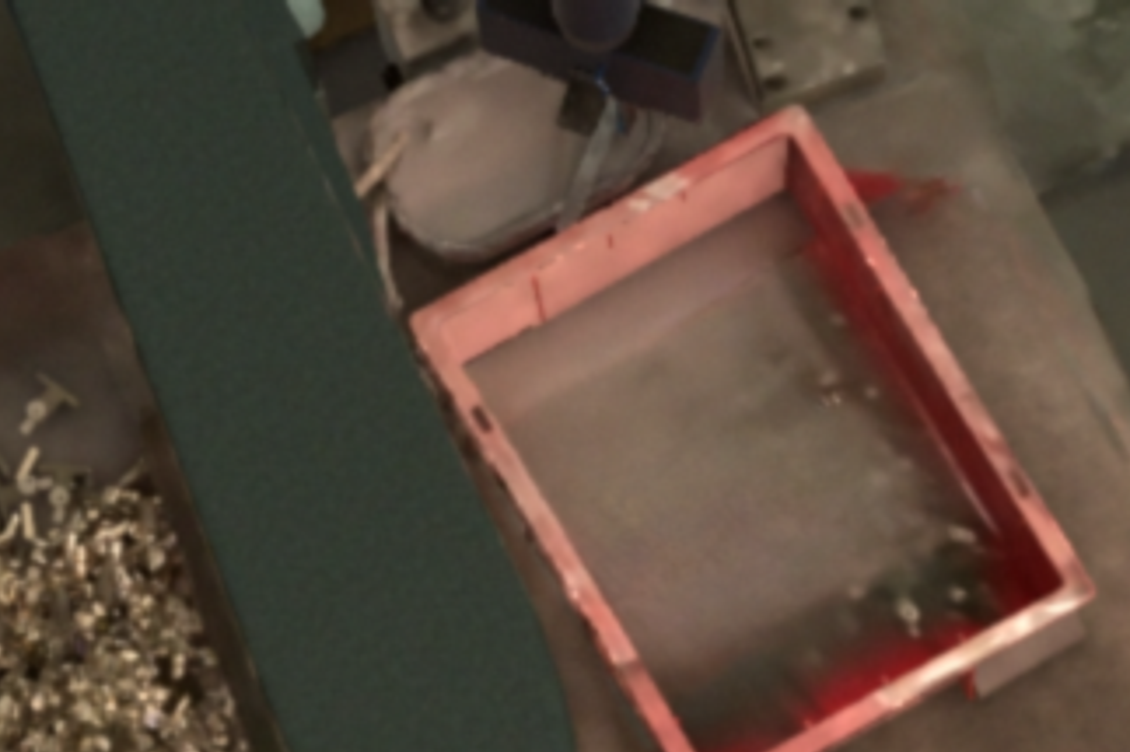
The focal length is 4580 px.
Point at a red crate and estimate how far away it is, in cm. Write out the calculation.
Location: (792, 505)
Endpoints: (595, 213), (899, 712)
Span in the image = √((899 - 595)² + (712 - 213)²) = 584 px
Physical span ≈ 40.3 cm
Depth = focal length × physical span / span in the image = 4580 × 40.3 / 584 = 316.1 cm
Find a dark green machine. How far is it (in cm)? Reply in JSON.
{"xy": [309, 519], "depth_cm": 253.5}
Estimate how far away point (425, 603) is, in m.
2.512
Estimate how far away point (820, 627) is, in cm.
312.3
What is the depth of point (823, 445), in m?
3.157
